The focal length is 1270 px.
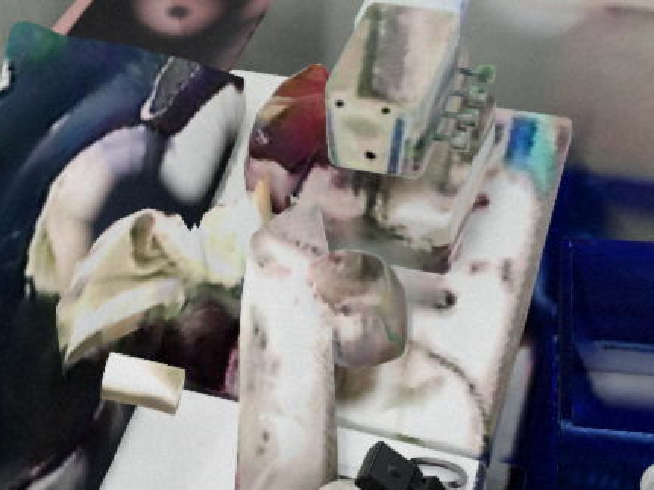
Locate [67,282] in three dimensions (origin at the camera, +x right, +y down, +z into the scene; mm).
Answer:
(-307, 45, 1494)

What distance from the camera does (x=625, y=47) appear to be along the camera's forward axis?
7.905ft

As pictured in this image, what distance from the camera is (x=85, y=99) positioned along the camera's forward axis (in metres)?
1.524

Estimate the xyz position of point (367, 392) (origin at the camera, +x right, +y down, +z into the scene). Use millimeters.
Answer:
(45, 169, 1517)

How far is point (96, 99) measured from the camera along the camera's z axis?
153.6 centimetres

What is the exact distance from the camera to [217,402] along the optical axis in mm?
1511

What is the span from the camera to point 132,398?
1.357 meters

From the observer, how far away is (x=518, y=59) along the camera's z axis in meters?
2.496

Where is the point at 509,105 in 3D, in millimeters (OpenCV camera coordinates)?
(361, -282, 2579)

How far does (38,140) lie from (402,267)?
49.4 cm

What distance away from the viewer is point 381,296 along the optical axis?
1.510 m

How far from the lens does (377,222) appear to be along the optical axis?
5.290ft

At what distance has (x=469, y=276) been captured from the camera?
164.5 centimetres
